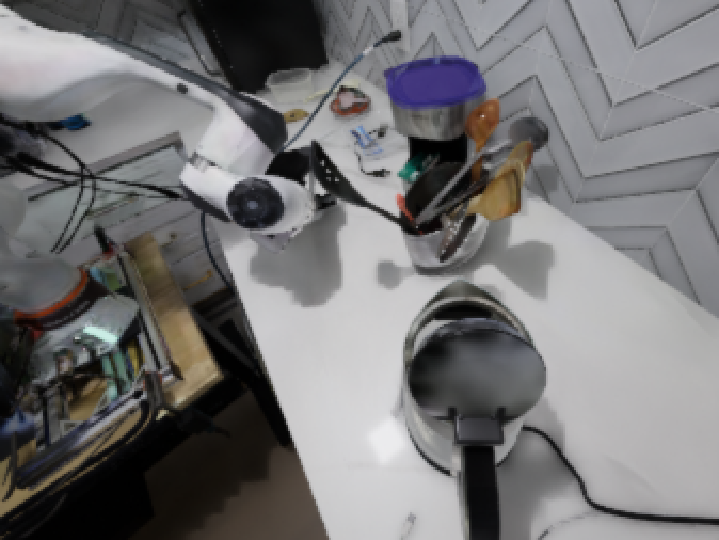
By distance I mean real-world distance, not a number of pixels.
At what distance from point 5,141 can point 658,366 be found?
1.75 m

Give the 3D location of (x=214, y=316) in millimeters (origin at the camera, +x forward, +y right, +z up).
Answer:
(1817, -677, -179)

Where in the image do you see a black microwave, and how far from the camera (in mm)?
(257, 45), 1030 mm

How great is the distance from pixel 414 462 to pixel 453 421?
0.782ft

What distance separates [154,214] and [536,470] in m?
1.38

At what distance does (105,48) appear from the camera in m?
0.40

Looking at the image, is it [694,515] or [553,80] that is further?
[553,80]

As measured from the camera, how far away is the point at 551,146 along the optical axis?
1.822 ft

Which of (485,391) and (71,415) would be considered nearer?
(485,391)

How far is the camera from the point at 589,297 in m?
0.53

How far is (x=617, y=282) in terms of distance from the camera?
21.03 inches

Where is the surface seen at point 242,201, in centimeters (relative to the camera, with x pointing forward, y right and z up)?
(44.1, -14.3, 9.9)

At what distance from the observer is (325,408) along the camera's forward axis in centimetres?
55.1

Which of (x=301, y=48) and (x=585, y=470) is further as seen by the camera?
(x=301, y=48)

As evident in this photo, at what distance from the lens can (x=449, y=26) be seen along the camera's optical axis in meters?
0.61

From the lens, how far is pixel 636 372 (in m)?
0.47

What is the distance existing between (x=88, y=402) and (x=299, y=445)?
1.945 ft

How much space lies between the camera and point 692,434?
1.374 feet

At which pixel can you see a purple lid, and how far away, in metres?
[444, 86], 0.527 metres
